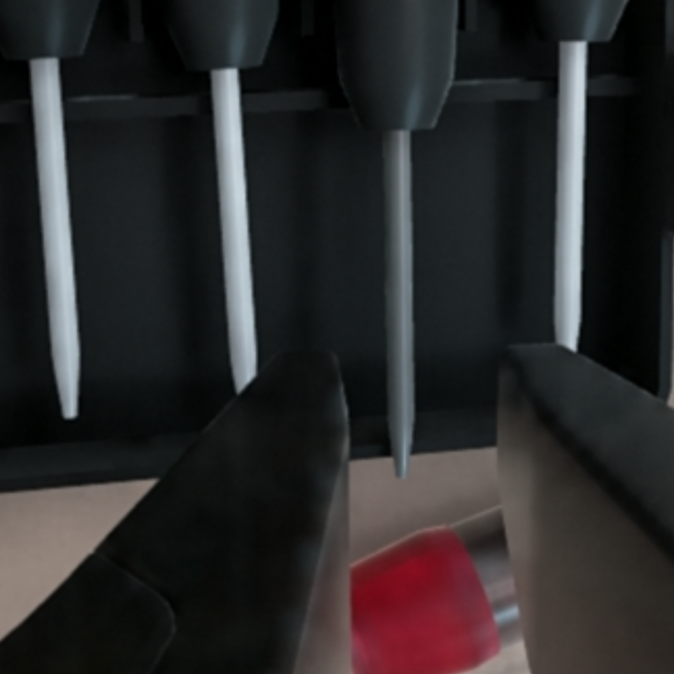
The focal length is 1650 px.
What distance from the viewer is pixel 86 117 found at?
0.130 metres

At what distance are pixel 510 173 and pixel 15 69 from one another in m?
0.044

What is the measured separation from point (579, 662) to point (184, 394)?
0.056m

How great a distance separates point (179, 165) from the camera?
0.447 ft

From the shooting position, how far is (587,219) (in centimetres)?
14.7

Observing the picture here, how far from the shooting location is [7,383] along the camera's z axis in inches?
5.37

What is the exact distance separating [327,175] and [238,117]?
1.2cm

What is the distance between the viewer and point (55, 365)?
0.132m

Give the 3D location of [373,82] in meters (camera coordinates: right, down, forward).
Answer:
(0.003, -0.020, 0.128)

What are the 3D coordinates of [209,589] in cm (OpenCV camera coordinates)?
(-0.6, 1.1, 7.3)

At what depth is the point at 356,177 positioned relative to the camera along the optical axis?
14.0 cm

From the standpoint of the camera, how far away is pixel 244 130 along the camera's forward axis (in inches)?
5.39

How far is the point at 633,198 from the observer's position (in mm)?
145

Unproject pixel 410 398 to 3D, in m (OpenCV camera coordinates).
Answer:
(0.006, 0.005, 0.136)

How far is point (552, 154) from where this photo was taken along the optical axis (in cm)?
14.5

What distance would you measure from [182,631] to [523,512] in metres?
0.038
